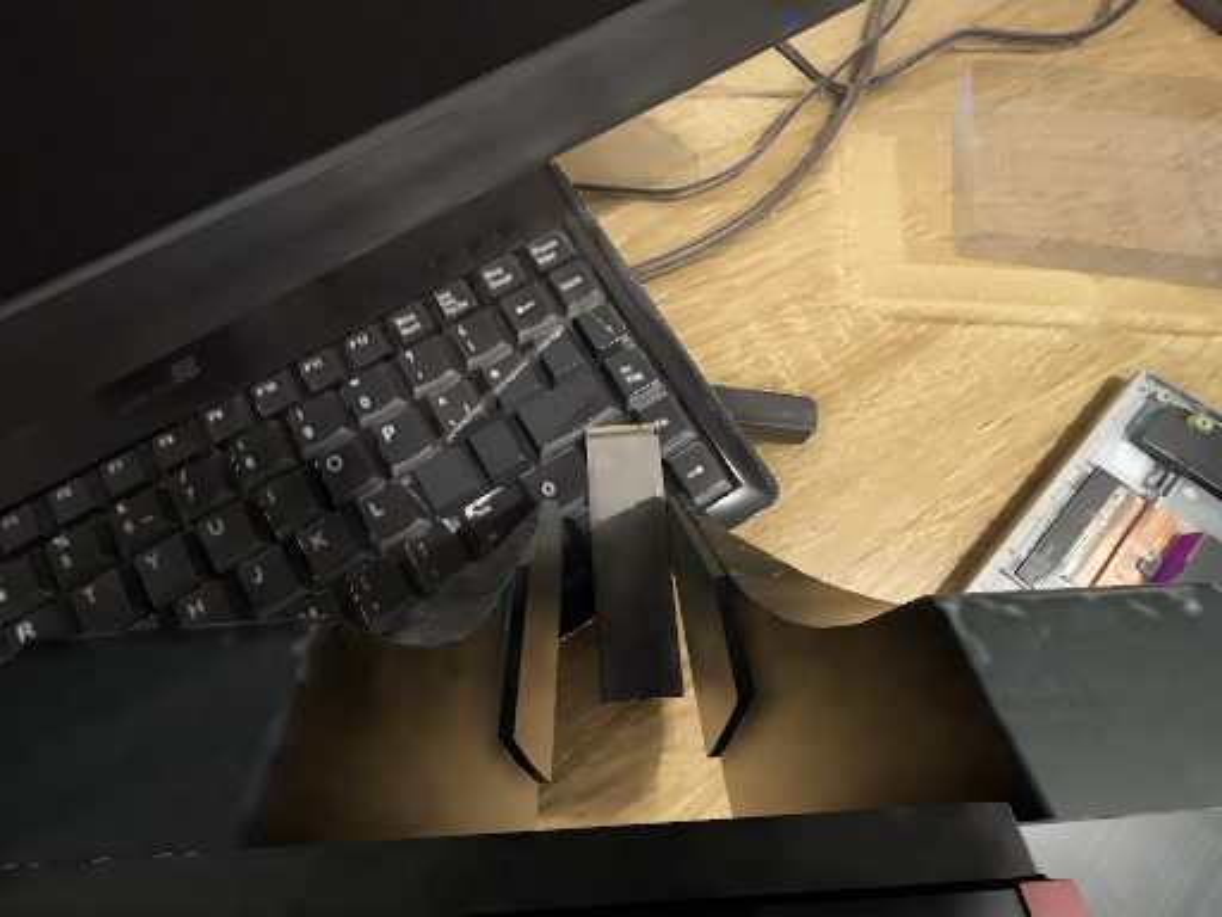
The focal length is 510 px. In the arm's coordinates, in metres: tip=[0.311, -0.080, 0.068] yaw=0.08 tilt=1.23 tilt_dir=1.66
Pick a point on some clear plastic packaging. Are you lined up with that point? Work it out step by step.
Clear plastic packaging: pixel (1015, 173)
Spot straight below the gripper: (612, 503)
Offset right in the picture ≈ 0.181 m
Offset up in the picture ≈ 0.140 m
Picture right, in the arm's axes = (cos(yaw), sin(yaw)) = (cos(0.08), sin(0.08)) = (0.997, 0.080)
Picture up, in the arm's axes = (-sin(yaw), cos(yaw)) = (-0.080, 0.997)
Move = offset right × picture right + offset up × picture up = 0.181 × (0.997, 0.080) + 0.140 × (-0.080, 0.997) = (0.169, 0.154) m
New position = tip + move = (0.311, -0.080) + (0.169, 0.154) = (0.480, 0.074) m
Distance to move = √(0.169² + 0.154²) = 0.229 m
Lined up (within 0.02 m)? 0.229 ≥ 0.02, so no
